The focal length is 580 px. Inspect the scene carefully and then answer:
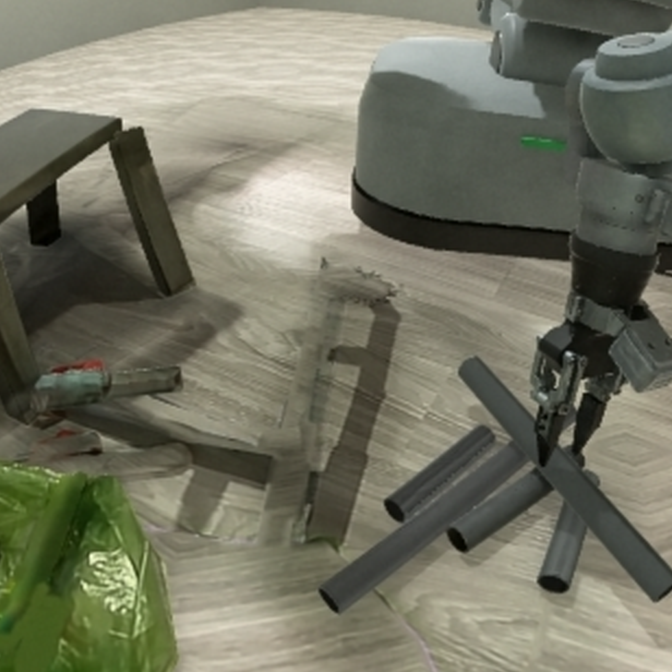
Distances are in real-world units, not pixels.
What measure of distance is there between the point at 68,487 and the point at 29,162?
357mm

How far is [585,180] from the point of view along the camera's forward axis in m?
0.364

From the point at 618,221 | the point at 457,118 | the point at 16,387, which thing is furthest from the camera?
the point at 457,118

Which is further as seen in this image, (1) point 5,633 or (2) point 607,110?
(1) point 5,633

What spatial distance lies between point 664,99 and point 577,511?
33.0 centimetres

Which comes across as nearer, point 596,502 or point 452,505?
point 596,502

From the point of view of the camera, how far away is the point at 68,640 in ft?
1.270

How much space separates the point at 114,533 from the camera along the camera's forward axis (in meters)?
0.467

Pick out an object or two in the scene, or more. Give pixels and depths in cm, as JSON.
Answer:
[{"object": "short gray pipe", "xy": [433, 472], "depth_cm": 49.6}, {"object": "long gray pipe", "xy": [596, 511], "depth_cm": 42.0}, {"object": "green plastic bag", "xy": [14, 596], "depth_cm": 41.1}]

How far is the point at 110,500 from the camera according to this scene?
1.627 ft

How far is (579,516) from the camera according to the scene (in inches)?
17.16

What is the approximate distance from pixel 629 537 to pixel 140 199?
0.677 m

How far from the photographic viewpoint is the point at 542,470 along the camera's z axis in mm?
474

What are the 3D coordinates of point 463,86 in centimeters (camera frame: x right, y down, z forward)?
(15.0, -31.8, 67.7)

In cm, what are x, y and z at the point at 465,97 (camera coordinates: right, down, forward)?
(14.9, -29.5, 66.0)

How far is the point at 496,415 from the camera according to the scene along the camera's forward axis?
52.9 centimetres

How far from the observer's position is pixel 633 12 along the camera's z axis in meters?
0.555

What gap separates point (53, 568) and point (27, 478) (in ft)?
0.367
